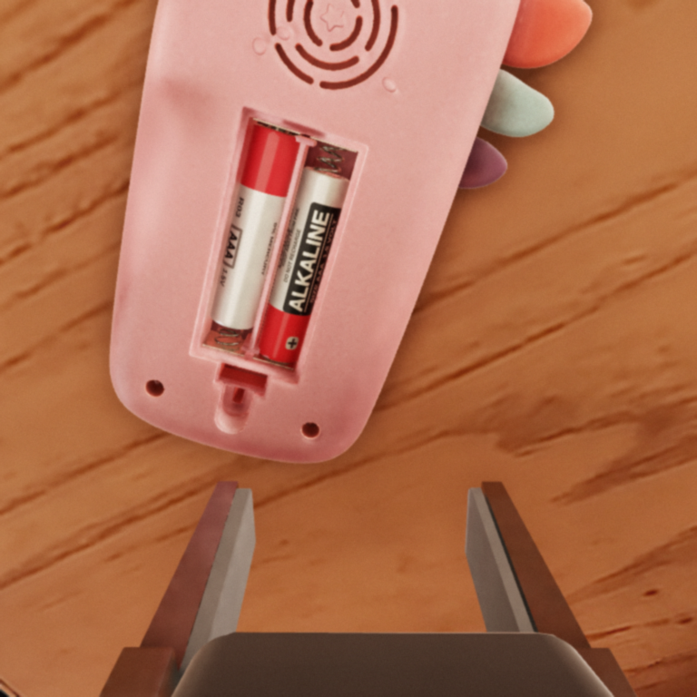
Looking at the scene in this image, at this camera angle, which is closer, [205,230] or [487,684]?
[487,684]

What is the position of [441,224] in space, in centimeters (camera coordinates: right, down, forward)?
(2.0, -2.6, 11.9)

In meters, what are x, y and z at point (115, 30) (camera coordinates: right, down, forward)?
(-0.052, -0.071, 0.124)

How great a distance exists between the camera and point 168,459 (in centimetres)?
16.4

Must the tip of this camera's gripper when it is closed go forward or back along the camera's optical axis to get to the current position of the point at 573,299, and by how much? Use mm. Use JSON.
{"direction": "forward", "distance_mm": 30}

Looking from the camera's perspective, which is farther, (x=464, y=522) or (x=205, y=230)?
(x=464, y=522)

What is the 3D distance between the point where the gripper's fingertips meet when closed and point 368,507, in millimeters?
56

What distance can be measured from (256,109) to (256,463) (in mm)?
99

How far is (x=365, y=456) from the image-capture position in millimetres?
163

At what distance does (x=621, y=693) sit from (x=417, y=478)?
3.95 inches

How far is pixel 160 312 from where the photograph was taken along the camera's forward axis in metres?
0.122

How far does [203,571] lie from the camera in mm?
91

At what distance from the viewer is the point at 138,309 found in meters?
0.122

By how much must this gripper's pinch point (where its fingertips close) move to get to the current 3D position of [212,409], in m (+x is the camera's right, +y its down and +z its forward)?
(-0.034, -0.020, 0.014)

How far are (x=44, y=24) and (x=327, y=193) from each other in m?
0.075

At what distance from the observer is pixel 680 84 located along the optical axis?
127 mm

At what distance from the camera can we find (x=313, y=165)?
0.404 feet

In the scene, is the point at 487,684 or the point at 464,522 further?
the point at 464,522

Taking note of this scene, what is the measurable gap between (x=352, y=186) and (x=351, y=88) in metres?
0.018

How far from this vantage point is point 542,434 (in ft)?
0.526

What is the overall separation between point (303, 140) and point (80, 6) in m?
0.061

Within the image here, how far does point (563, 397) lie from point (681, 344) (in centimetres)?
3.4

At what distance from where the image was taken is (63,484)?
0.549 ft

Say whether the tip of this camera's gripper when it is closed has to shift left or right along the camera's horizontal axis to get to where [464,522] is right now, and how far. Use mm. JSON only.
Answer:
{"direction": "right", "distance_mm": 33}

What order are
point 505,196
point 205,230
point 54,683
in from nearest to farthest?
point 205,230 → point 505,196 → point 54,683

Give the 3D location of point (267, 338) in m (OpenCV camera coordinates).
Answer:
(-0.019, -0.002, 0.128)

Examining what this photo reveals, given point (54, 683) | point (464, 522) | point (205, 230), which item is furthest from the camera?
point (54, 683)
